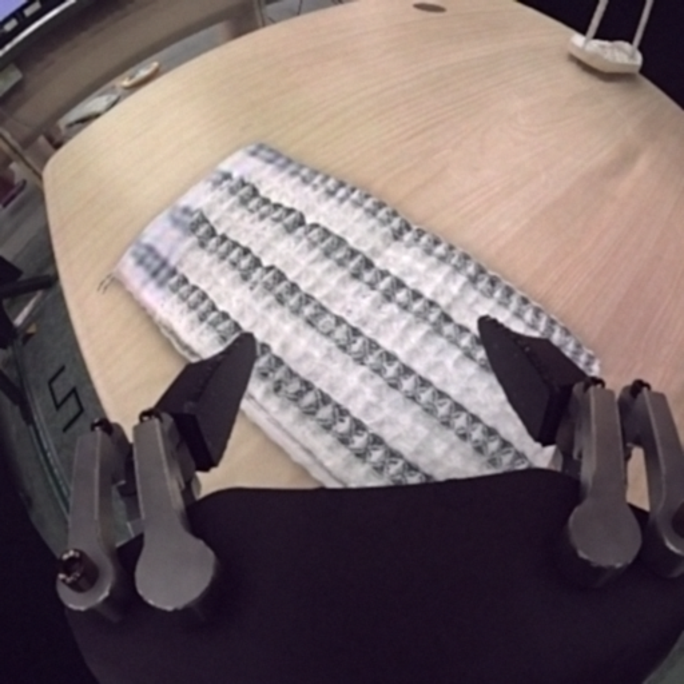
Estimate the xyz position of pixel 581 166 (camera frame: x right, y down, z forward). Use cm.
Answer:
(19.6, -14.3, 20.9)

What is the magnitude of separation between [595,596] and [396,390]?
134 mm

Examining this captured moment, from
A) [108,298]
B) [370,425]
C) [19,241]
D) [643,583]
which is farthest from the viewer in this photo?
[19,241]

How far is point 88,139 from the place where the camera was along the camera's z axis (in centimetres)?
25.8

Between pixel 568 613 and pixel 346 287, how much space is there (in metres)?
0.165

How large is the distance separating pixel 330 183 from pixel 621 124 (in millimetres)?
339

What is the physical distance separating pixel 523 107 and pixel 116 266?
355 mm

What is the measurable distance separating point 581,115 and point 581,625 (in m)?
0.393

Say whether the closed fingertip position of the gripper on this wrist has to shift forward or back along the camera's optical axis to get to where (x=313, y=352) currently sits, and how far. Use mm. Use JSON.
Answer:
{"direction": "forward", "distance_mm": 30}

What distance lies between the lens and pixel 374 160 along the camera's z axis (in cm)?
21.2

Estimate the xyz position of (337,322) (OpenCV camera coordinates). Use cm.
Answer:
(-0.2, -1.0, 17.1)

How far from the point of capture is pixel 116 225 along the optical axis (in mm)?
211

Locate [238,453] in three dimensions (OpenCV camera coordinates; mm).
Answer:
(-51, 55, 159)

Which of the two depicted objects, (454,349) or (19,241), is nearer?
(454,349)

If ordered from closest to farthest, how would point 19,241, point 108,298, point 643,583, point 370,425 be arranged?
point 643,583
point 370,425
point 108,298
point 19,241

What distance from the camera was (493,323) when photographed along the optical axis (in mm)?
108

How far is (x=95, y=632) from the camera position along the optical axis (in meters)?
0.024

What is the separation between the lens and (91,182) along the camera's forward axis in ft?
0.761

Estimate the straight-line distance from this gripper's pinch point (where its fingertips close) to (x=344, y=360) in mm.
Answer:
33

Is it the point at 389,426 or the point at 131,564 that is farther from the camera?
the point at 389,426

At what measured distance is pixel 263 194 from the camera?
0.196 m

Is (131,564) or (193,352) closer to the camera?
(131,564)

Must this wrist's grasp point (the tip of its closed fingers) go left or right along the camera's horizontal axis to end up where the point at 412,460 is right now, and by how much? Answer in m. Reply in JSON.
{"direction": "right", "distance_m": 0.023}

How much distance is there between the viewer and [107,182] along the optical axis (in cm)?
22.9

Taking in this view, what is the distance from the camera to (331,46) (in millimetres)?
275

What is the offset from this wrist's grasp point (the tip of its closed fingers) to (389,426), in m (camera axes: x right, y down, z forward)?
(0.013, 0.045, 0.018)

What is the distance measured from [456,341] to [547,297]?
68 mm
